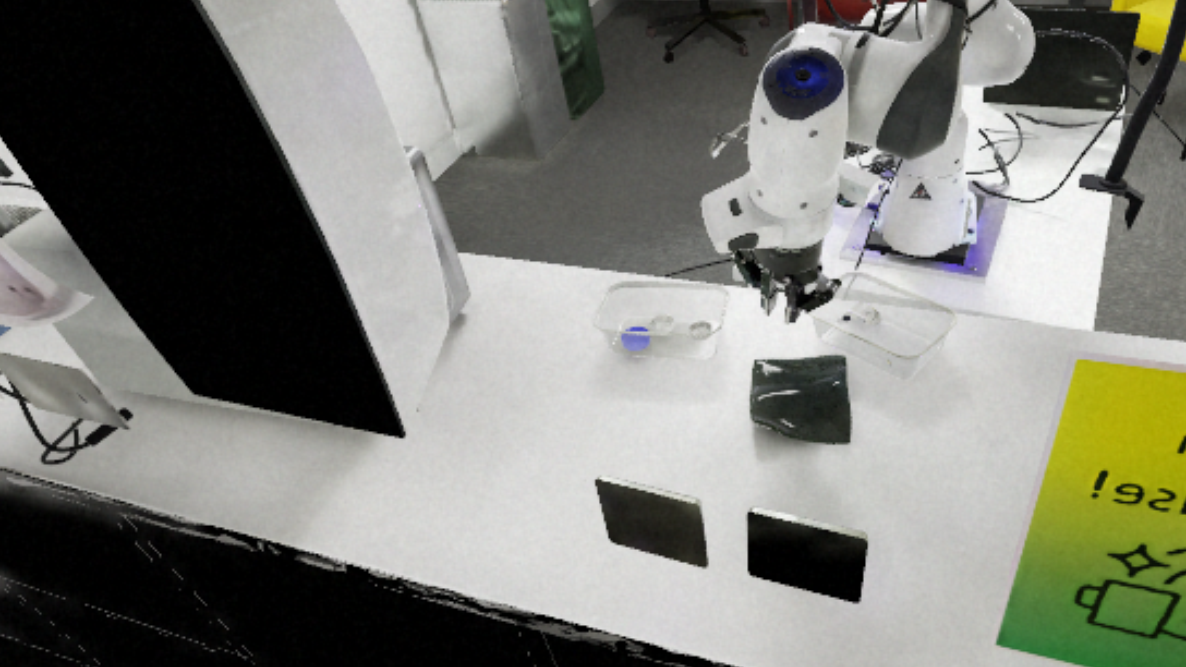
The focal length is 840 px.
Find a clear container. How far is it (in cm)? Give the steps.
Location: (670, 299)
Opposite edges: (595, 315), (723, 323)
Size in pixels = √((723 − 595)² + (323 − 315)²) = 128 px
Actual size ≈ 17.8 cm
Distance = focal length × actual size ÷ size in pixels = 840 × 17.8 ÷ 128 = 116.8 cm
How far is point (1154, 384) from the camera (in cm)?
42.5
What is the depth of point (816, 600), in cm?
83.3
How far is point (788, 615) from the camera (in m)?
0.82
